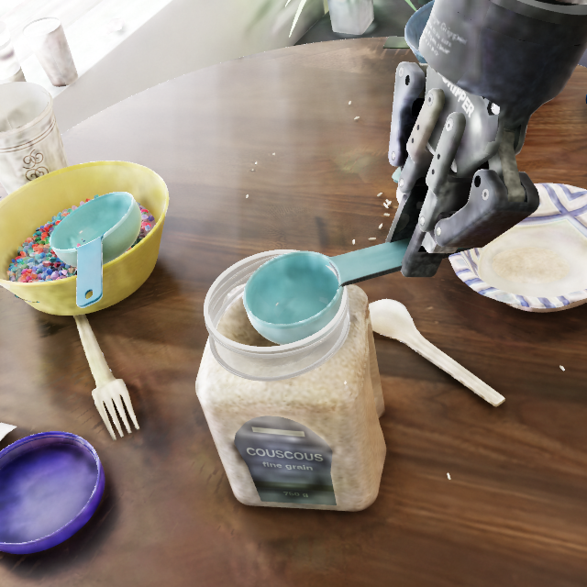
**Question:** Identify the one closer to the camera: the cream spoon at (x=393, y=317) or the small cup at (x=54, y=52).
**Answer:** The cream spoon.

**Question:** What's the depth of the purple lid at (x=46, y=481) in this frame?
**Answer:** Approximately 24.7 inches.

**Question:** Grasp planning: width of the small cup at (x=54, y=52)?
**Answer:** Approximately 2.3 inches.

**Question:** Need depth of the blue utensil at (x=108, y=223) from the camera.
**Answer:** Approximately 30.7 inches.

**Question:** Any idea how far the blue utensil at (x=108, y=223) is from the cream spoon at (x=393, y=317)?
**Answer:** Approximately 10.9 inches.

